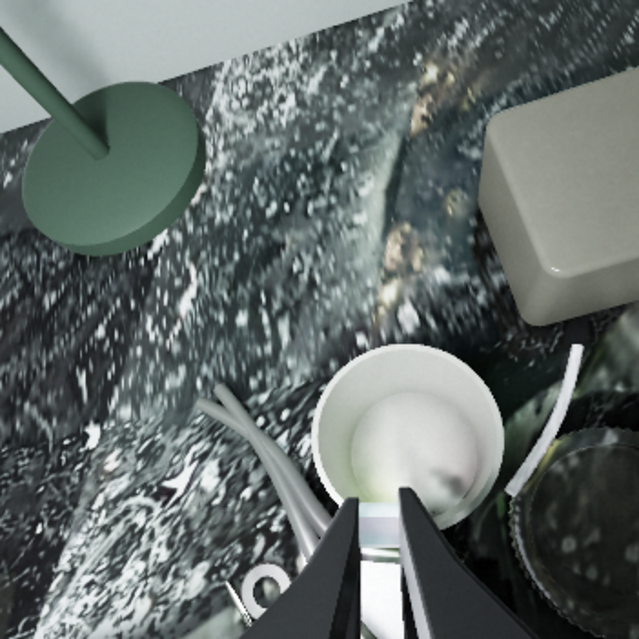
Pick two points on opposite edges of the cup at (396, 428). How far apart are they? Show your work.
Real size ≈ 6.0 cm
Opposite edges: (315, 409), (502, 453)
Apparent size = √((502 − 315)² + (453 − 409)²) = 192 px
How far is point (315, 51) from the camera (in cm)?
29.1
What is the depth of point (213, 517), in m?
0.219
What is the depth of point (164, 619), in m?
0.210
